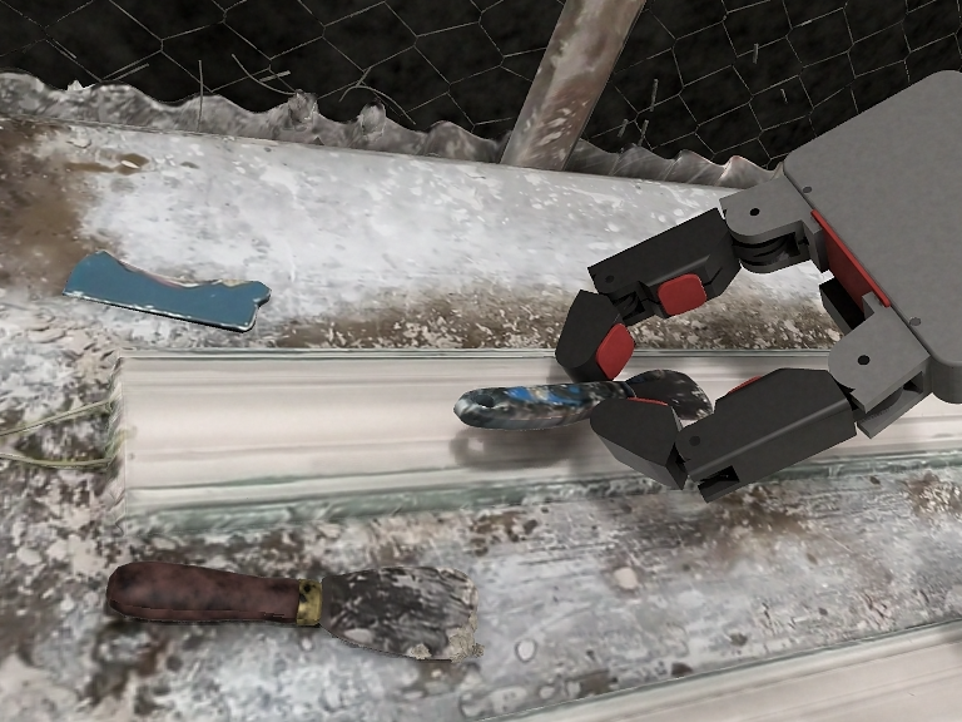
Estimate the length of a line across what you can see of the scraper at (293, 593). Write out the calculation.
True size ≈ 19.5 cm
Edges: (115, 569), (477, 619)
Size in pixels = √((477 - 115)² + (619 - 569)²) = 365 px
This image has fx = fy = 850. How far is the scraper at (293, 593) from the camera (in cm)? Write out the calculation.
Distance = focal length × true size / size in pixels = 850 × 19.5 / 365 = 45.4 cm
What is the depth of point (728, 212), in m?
0.519
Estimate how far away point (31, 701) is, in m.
0.389
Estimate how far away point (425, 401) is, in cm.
54.1
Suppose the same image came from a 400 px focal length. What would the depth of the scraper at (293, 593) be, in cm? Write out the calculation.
Distance = focal length × true size / size in pixels = 400 × 19.5 / 365 = 21.4 cm
